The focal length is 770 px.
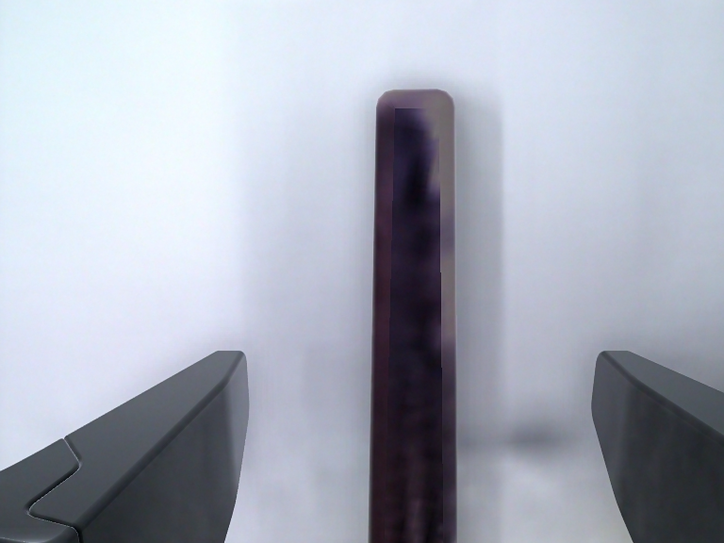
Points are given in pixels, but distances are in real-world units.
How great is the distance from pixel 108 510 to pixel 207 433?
0.96 inches

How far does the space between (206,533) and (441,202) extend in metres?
0.05

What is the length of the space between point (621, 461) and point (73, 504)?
0.220 feet

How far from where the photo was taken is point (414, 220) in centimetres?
10.6

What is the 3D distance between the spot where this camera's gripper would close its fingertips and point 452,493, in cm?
1.9

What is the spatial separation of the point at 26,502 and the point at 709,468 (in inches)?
2.53

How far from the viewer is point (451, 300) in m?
0.11

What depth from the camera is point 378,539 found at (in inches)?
4.65

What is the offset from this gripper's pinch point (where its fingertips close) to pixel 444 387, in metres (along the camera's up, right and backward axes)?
(0.000, 0.004, -0.001)

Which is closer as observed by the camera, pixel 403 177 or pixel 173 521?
pixel 173 521

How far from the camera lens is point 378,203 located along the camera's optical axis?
0.11 metres

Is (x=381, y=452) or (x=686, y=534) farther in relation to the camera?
(x=381, y=452)

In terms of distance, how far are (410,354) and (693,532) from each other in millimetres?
43

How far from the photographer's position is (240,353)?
106 mm

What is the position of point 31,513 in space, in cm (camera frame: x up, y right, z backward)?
(-1.9, -2.6, -6.1)

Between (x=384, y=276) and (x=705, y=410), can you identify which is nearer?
(x=705, y=410)

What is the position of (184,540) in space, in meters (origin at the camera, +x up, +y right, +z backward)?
(-0.029, -0.019, -0.082)

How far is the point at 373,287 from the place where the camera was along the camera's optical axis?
0.11m

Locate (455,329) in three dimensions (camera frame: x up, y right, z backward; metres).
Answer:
(-0.008, 0.014, -0.112)

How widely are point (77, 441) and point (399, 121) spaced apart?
5.7cm

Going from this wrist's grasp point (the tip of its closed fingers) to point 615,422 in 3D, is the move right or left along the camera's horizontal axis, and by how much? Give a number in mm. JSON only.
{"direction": "right", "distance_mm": 25}

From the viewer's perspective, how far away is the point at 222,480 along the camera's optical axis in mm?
94

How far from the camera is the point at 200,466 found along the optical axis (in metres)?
0.09

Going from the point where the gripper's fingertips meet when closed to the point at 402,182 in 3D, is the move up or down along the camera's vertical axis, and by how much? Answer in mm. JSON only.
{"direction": "up", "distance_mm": 29}

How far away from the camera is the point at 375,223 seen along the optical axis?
4.27 inches
